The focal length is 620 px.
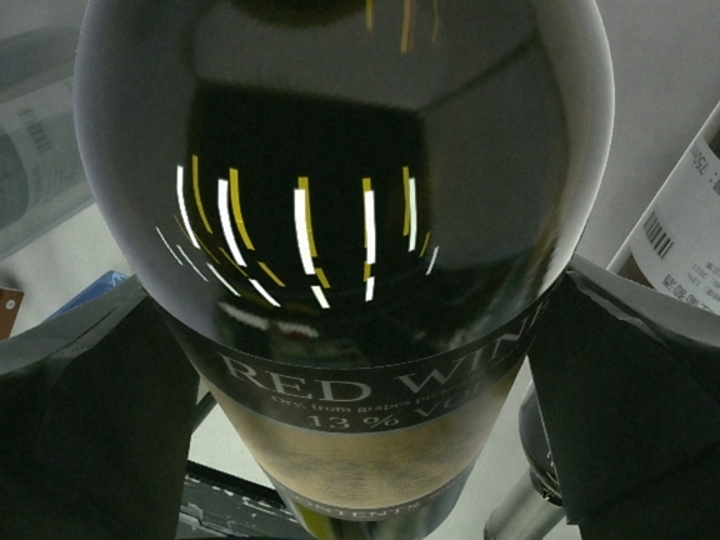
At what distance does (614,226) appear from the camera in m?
0.268

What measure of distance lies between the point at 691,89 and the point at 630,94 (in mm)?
21

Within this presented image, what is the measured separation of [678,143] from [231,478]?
43.6 centimetres

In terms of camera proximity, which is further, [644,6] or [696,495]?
[644,6]

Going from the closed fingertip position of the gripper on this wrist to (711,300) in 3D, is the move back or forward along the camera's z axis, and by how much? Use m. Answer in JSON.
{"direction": "forward", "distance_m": 0.047}

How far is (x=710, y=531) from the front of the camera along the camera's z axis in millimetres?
77

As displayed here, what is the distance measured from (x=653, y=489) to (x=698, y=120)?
18.8 centimetres

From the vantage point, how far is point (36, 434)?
0.244 feet

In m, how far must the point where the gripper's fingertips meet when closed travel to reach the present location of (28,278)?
0.405

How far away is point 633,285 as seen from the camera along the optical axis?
10.5cm

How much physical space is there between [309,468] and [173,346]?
0.036m

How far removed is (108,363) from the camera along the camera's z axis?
0.305 feet

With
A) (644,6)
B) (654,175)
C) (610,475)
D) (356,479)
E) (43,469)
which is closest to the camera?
(43,469)

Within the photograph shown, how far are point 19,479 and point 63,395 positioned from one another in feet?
0.036

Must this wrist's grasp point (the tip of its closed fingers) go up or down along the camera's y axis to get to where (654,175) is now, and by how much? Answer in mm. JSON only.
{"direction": "up", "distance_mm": 29}

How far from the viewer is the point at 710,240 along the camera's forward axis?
0.188 m

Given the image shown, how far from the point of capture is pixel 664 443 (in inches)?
3.27

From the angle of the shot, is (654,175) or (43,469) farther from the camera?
(654,175)

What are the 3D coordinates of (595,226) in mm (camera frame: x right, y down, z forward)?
(105, -19, 272)

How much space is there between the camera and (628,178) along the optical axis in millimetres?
254

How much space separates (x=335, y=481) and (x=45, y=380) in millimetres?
67

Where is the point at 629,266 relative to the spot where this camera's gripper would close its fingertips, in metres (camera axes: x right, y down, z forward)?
(0.097, 0.009, 0.075)

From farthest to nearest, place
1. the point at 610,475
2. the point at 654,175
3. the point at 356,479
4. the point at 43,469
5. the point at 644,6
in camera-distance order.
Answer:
the point at 654,175
the point at 644,6
the point at 356,479
the point at 610,475
the point at 43,469

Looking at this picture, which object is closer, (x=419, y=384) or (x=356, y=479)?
(x=419, y=384)

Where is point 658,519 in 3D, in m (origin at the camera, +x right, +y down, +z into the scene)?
(0.044, 0.037, 0.090)

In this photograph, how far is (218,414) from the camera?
46.9 centimetres

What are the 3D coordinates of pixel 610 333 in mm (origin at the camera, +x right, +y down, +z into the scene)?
(39, 10, 96)
